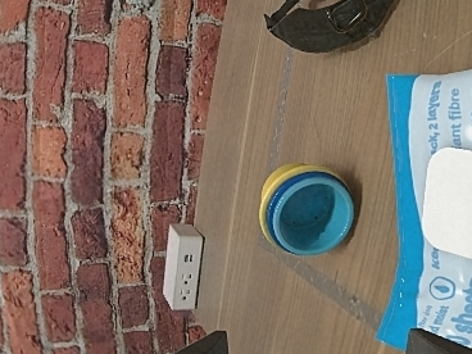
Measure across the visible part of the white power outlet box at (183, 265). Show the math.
Actual size ~ 15.3 cm
Edges: (179, 310), (187, 224)
Apparent size = sqrt((187 - 179)**2 + (310 - 224)**2) = 86 px
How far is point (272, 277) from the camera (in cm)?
53.5
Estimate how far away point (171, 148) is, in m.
0.779
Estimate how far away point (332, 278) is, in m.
0.432
